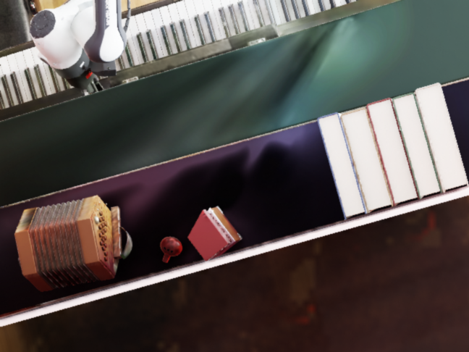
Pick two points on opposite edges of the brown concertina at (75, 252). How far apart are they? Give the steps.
Real size ~ 17.4 cm
Endpoints: (65, 203), (81, 282)
Size in the image = sqrt((81 - 65)**2 + (282 - 203)**2) = 81 px
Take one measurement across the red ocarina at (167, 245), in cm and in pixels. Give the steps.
Real size ~ 4.6 cm
Endpoints: (163, 239), (174, 256)
Size in the image = sqrt((174 - 163)**2 + (256 - 239)**2) = 20 px
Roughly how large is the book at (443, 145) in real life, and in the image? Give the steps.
Real size ~ 19.6 cm
Endpoints: (427, 86), (455, 186)
Size in the image = sqrt((455 - 427)**2 + (186 - 86)**2) = 104 px
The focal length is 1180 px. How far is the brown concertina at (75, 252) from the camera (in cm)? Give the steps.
Depth = focal length * real size / size in the image = 1180 * 17.4 / 81 = 253.5 cm
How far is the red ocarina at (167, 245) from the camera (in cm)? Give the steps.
Depth = focal length * real size / size in the image = 1180 * 4.6 / 20 = 271.4 cm
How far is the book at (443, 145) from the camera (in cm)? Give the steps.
Depth = focal length * real size / size in the image = 1180 * 19.6 / 104 = 222.4 cm
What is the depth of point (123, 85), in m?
2.621
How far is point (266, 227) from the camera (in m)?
2.586
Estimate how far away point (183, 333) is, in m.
3.960
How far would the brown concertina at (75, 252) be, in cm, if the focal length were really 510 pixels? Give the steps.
Depth = focal length * real size / size in the image = 510 * 17.4 / 81 = 109.6 cm
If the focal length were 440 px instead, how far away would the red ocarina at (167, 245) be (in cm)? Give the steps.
Depth = focal length * real size / size in the image = 440 * 4.6 / 20 = 101.2 cm
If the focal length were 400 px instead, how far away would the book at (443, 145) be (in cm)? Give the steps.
Depth = focal length * real size / size in the image = 400 * 19.6 / 104 = 75.4 cm
